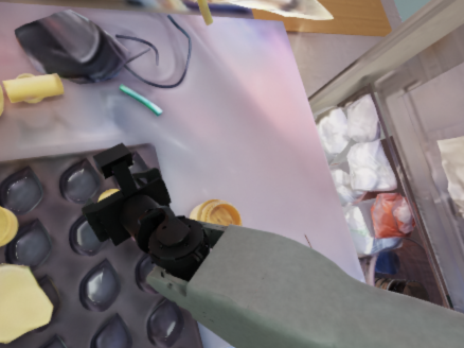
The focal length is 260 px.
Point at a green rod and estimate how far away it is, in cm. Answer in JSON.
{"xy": [145, 103], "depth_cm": 58.8}
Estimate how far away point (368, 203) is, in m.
1.37
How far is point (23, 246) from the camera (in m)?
0.46
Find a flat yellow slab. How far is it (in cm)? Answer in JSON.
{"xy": [10, 316], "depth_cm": 40.4}
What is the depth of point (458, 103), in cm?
92.4
